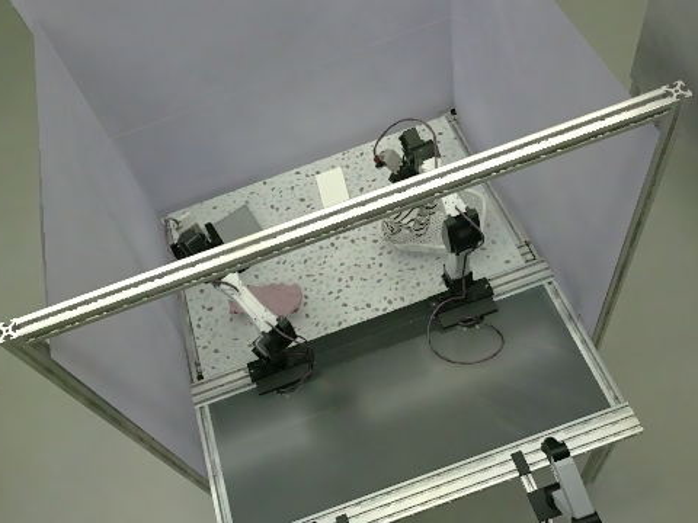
Prompt: For this image, determine the depth of pixel 205,195.
Response: ~8.5 feet

Prompt: Please estimate how far pixel 396,324 lies from pixel 287,191.
Response: ~2.3 feet

Prompt: Can you tell how far pixel 374,103 is from the camera?
Response: ~8.2 feet

Prompt: Estimate how far from the lens pixel 505,273 is.
Response: ~7.4 feet

